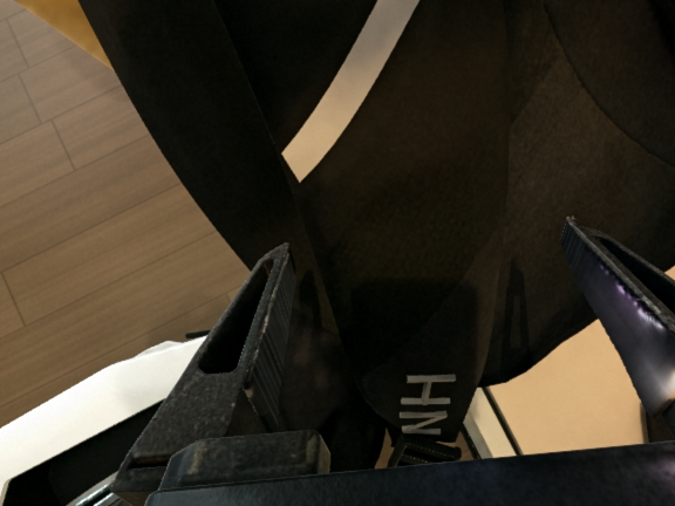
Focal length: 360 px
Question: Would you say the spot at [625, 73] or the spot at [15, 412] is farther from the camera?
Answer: The spot at [15, 412]

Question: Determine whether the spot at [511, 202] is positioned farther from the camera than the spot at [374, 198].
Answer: Yep

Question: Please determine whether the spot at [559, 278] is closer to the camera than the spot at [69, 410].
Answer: Yep

